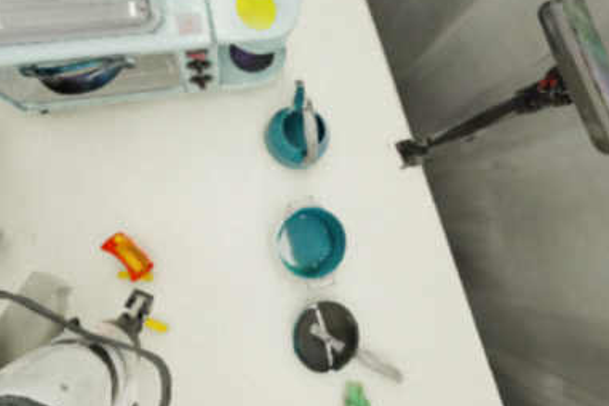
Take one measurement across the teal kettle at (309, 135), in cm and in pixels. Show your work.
True span ≈ 11.1 cm
Opposite edges: (276, 111), (327, 149)
Span in pixels = √((327 - 276)² + (149 - 111)²) = 64 px
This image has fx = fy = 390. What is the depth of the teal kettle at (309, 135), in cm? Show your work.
Depth = focal length · true span / span in pixels = 390 · 11.1 / 64 = 67.6 cm
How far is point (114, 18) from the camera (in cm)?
51.3
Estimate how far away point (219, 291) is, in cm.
65.3
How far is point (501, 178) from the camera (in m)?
0.801
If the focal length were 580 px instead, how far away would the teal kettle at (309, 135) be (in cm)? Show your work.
Depth = focal length · true span / span in pixels = 580 · 11.1 / 64 = 100.6 cm
